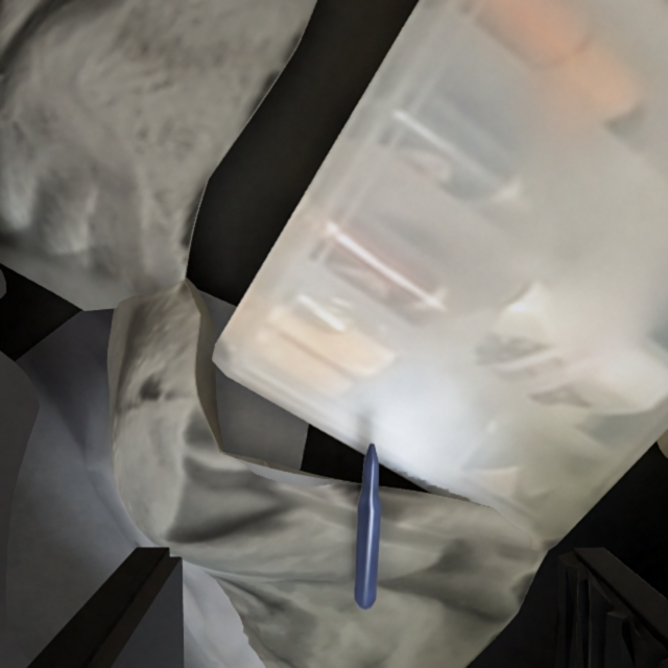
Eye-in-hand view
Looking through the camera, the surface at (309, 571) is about 16 cm away.
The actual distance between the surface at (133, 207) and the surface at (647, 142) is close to 20 cm.
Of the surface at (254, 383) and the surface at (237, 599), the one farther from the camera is the surface at (237, 599).
